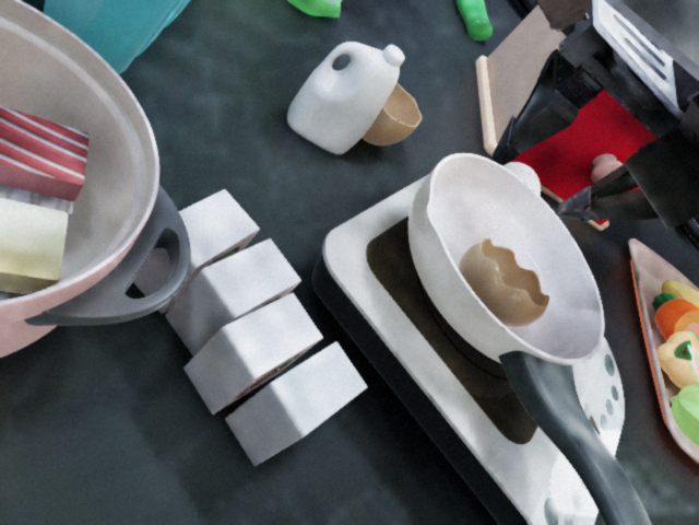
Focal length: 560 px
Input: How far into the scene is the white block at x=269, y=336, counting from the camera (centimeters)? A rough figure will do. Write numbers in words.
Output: Twenty centimetres.
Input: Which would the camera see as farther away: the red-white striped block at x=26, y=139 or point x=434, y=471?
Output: Point x=434, y=471.
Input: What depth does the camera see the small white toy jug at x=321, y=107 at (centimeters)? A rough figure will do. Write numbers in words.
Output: Thirty-one centimetres.
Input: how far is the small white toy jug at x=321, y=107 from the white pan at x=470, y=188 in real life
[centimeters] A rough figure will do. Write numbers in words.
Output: Nine centimetres.
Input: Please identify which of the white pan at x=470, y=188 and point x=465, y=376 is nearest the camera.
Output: Point x=465, y=376.
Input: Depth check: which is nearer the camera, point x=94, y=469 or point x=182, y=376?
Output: Point x=94, y=469.
